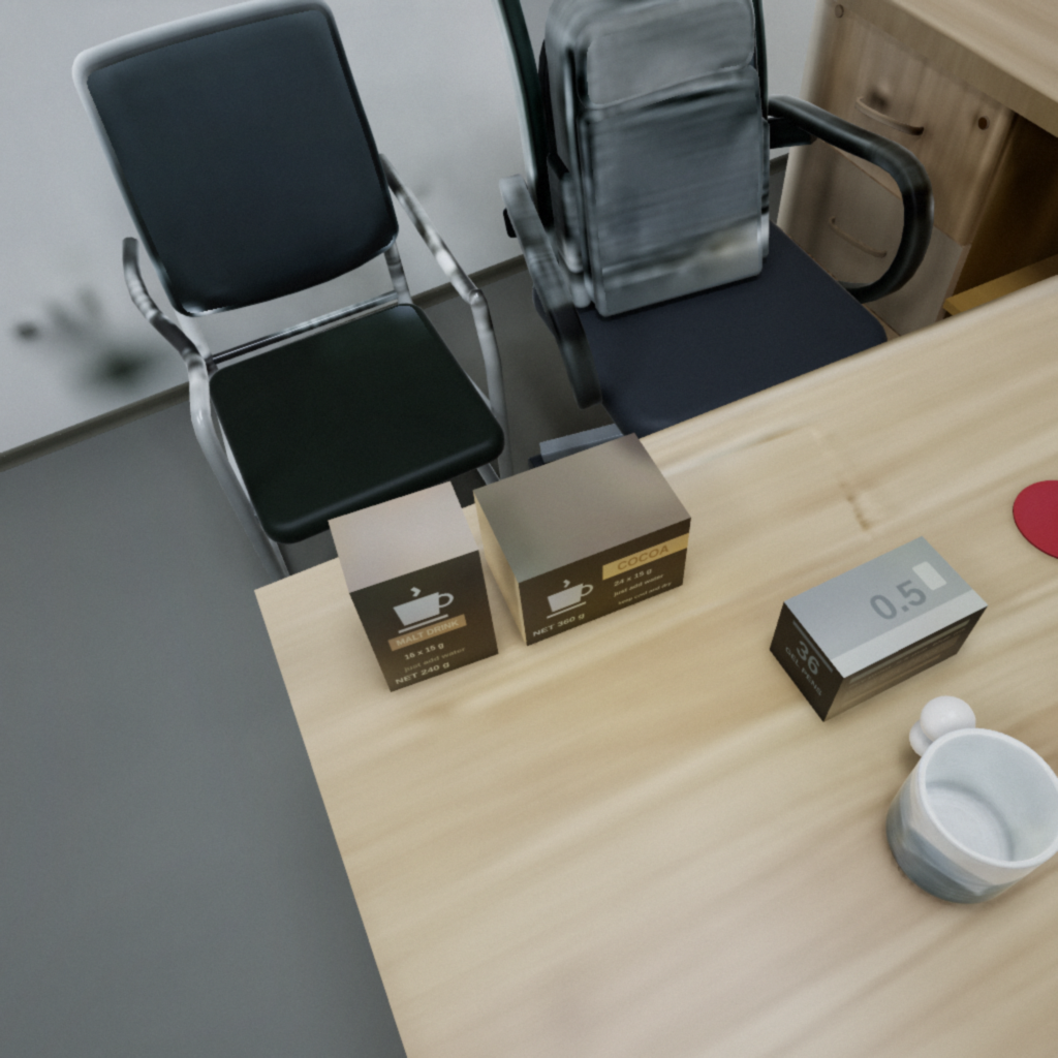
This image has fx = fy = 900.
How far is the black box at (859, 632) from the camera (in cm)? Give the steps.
True size ≈ 15.2 cm
Endpoints: (785, 671), (963, 579)
Size in the image = √((963 − 785)² + (671 − 579)²) = 200 px
Depth = focal length × true size ÷ size in the image = 900 × 15.2 ÷ 200 = 68.4 cm
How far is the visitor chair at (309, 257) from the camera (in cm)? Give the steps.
True size ≈ 46.9 cm
Endpoints: (157, 329), (420, 205)
Size in the image = √((420 − 157)² + (329 − 205)²) = 291 px
Depth = focal length × true size ÷ size in the image = 900 × 46.9 ÷ 291 = 145.1 cm
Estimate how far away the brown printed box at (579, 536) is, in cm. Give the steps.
True size ≈ 17.1 cm
Endpoints: (491, 571), (678, 498)
Size in the image = √((678 − 491)² + (571 − 498)²) = 201 px
Depth = focal length × true size ÷ size in the image = 900 × 17.1 ÷ 201 = 76.6 cm
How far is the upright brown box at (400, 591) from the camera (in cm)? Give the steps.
True size ≈ 9.5 cm
Endpoints: (355, 607), (481, 565)
Size in the image = √((481 − 355)² + (607 − 565)²) = 133 px
Depth = focal length × true size ÷ size in the image = 900 × 9.5 ÷ 133 = 64.3 cm
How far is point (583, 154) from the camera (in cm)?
133.3
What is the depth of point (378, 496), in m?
1.431
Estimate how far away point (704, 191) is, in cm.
141.4
